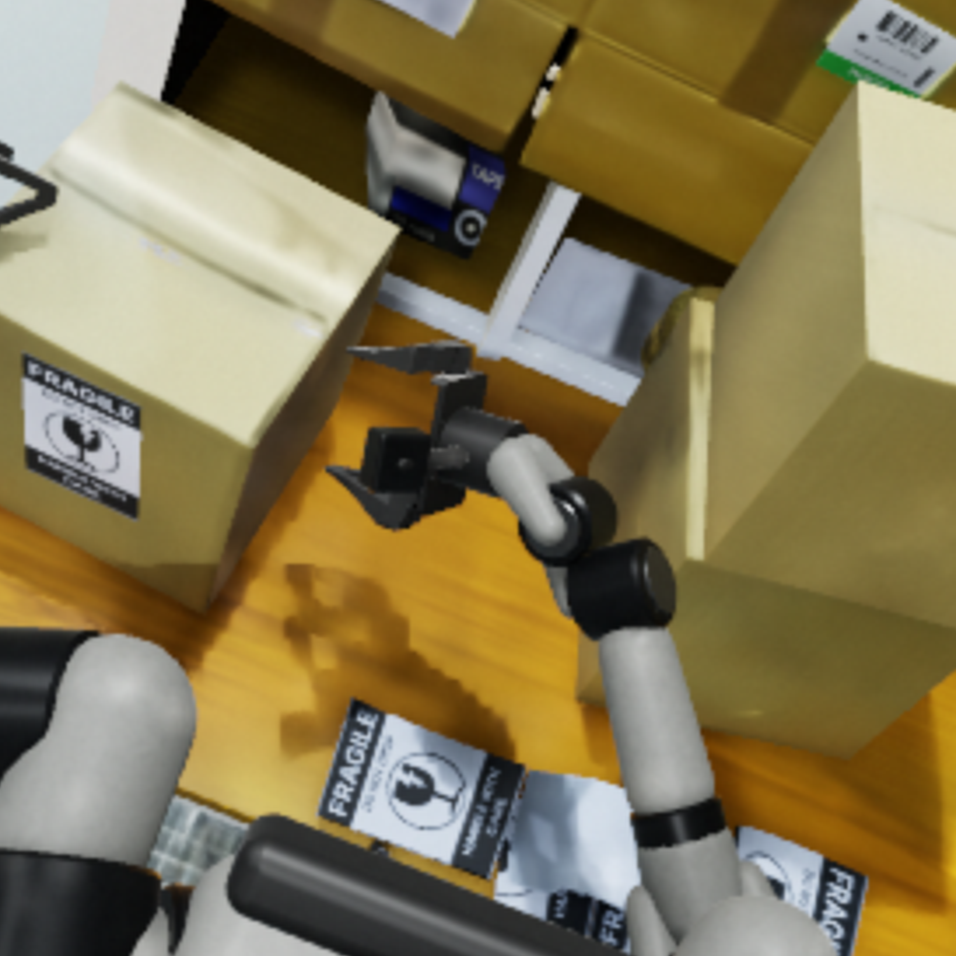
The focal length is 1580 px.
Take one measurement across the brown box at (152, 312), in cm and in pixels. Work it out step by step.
Physical size ≈ 35.1 cm
Opposite edges: (38, 524), (243, 144)
Size in the image = √((243 − 38)² + (524 − 144)²) = 432 px
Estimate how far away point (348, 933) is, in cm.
60.0
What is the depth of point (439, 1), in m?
1.22
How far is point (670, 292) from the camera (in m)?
1.64
